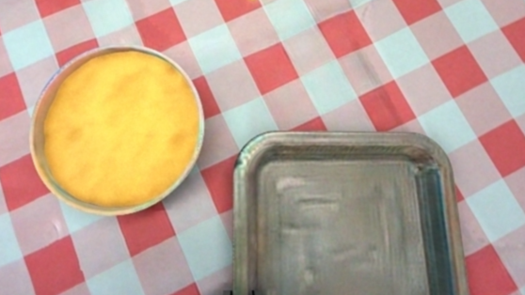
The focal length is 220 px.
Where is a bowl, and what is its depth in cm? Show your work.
Location: (38, 161)
Endpoints: (79, 55), (153, 203)
Span in the image = √((153 - 79)² + (203 - 55)²) = 165 px
Actual span ≈ 11.6 cm
Depth = focal length · actual span / span in the image = 220 · 11.6 / 165 = 15.5 cm
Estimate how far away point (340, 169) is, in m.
0.189
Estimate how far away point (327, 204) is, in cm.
18.4
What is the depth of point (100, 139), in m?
0.156
